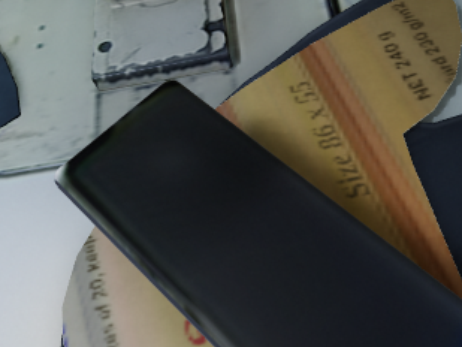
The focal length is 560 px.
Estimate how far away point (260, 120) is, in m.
0.232
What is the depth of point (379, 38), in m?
0.245
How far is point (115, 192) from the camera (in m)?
0.165
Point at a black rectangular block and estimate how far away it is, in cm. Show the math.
Pixel: (256, 240)
Endpoints: (210, 343), (345, 209)
Apparent span = √((345 - 210)² + (343 - 209)²) = 190 px
True span ≈ 5.2 cm
Distance from the camera = focal length · true span / apparent span = 560 · 5.2 / 190 = 15.3 cm
